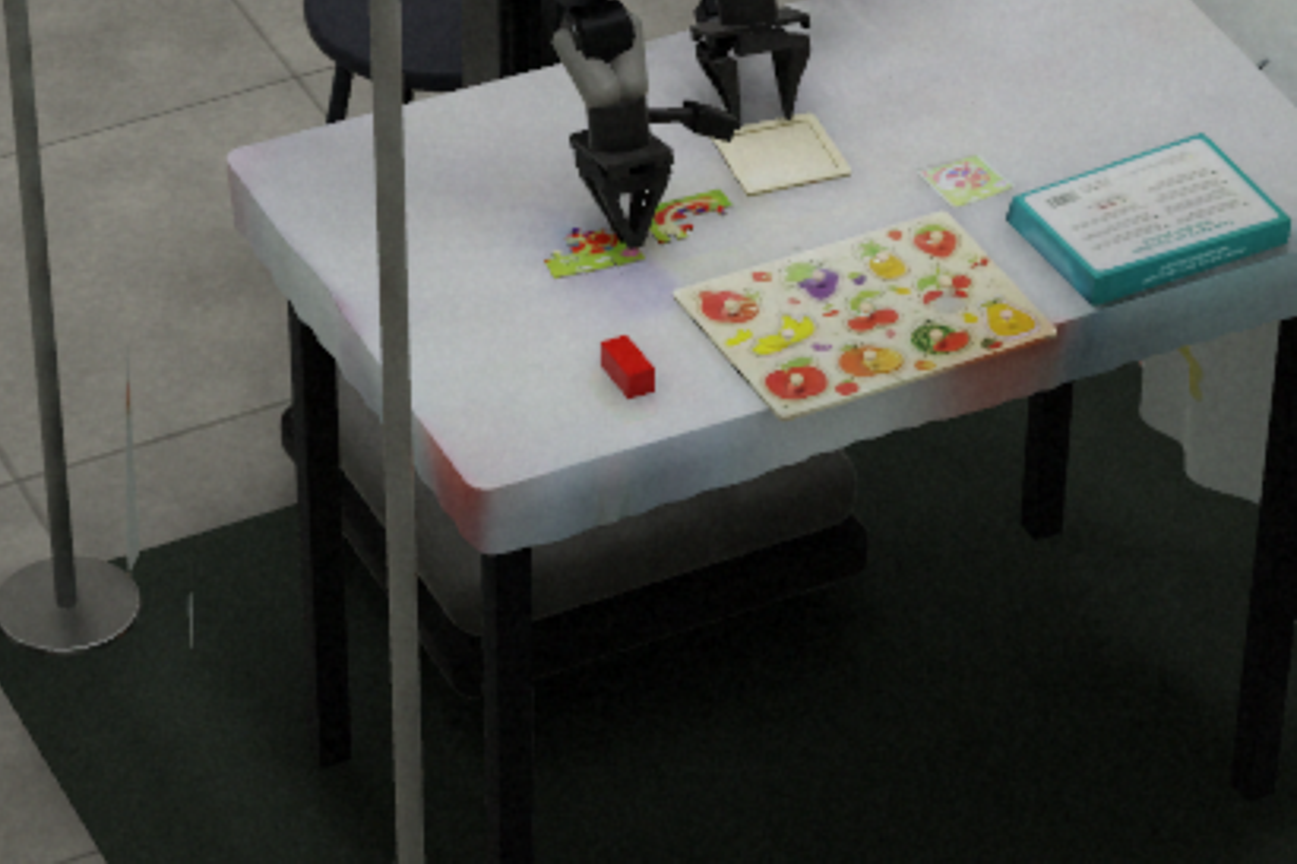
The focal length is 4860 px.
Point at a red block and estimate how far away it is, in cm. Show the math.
Position in the image: (618, 362)
Edges: (604, 339), (648, 392)
Span in the image = √((648 - 604)² + (392 - 339)²) = 69 px
Physical span ≈ 6.5 cm
Depth = focal length · physical span / span in the image = 4860 · 6.5 / 69 = 457.8 cm
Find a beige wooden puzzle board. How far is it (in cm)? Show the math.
Position in the image: (789, 144)
Edges: (728, 165), (834, 143)
Span in the image = √((834 - 728)² + (165 - 143)²) = 108 px
Physical span ≈ 10.7 cm
Depth = focal length · physical span / span in the image = 4860 · 10.7 / 108 = 481.5 cm
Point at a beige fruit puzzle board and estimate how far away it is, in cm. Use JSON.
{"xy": [918, 264], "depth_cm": 446.3}
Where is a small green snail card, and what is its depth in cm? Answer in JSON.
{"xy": [963, 178], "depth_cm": 457.8}
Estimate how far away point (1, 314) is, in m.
5.670
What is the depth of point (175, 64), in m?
6.078
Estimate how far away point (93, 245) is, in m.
5.776
